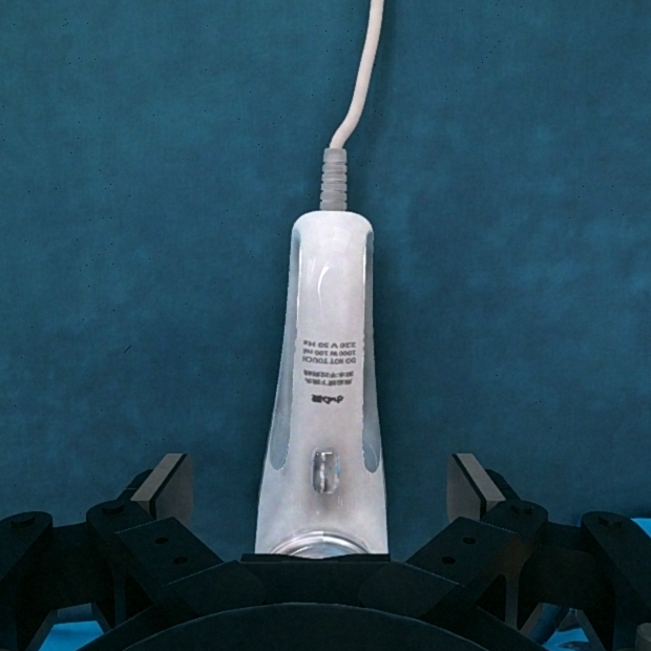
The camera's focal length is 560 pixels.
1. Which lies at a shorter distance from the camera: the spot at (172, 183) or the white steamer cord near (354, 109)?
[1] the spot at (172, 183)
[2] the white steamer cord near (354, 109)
2
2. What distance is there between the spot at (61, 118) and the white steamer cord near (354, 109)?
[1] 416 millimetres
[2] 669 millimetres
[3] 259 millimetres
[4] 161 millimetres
4
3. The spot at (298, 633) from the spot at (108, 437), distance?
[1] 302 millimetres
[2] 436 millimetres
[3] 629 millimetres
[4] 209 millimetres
1
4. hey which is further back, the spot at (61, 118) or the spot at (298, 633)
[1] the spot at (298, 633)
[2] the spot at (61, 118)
2
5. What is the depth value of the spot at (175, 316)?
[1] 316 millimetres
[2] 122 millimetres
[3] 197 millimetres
1
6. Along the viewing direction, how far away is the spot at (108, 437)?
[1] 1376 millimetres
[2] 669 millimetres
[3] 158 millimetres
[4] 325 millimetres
4
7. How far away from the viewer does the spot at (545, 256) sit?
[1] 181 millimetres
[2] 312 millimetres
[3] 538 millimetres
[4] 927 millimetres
2
